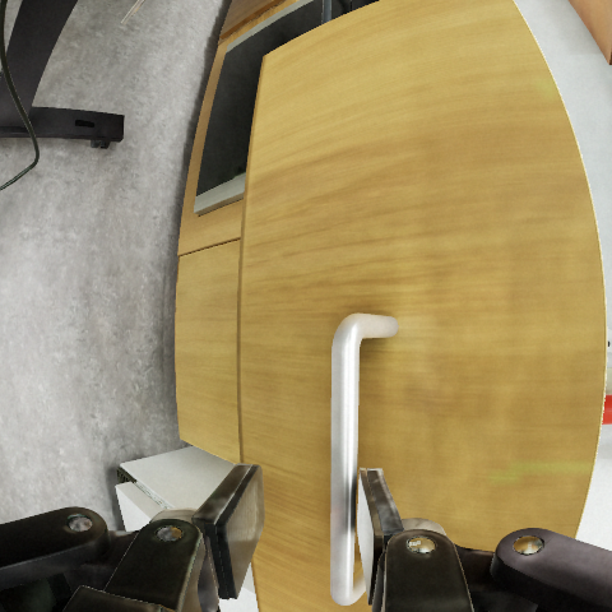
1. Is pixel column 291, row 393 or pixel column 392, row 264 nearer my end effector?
pixel column 291, row 393
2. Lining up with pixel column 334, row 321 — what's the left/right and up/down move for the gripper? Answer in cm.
0.7 centimeters to the right; 5.5 centimeters up
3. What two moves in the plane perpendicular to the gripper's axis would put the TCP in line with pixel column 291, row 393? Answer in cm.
1.1 centimeters to the left; 2.5 centimeters up
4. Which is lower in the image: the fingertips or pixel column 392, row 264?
the fingertips
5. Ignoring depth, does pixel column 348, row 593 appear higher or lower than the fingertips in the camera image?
lower
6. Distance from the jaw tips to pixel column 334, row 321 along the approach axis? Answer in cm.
3.4 centimeters
